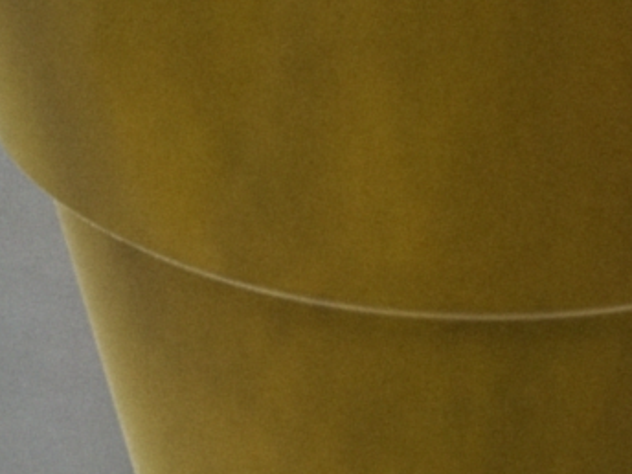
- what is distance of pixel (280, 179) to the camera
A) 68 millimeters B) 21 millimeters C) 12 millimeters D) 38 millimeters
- A)
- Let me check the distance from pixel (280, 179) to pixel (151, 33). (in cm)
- 0.9 centimeters
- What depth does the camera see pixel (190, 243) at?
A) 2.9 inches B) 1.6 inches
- A)
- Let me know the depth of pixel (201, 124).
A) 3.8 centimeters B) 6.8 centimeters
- B)
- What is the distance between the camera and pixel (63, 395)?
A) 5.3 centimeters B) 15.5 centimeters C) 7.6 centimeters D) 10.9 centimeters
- B)
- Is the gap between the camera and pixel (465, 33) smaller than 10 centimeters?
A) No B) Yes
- B)
